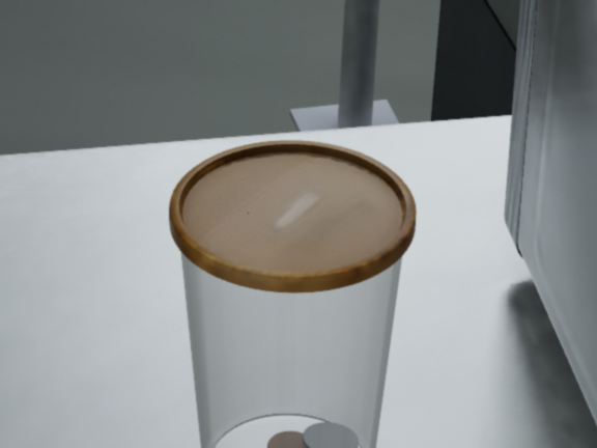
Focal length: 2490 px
Question: Can you measure the spot at pixel (442, 287) to the spot at pixel (500, 73)? (Unit: metres)
Answer: 1.095 m

Question: Let me know the depth of the spot at pixel (491, 305). (Unit: metres)
Answer: 1.172 m

Question: From the viewpoint of this shot, is the spot at pixel (249, 95) under 6.4 m away? Return a boolean.
Answer: true

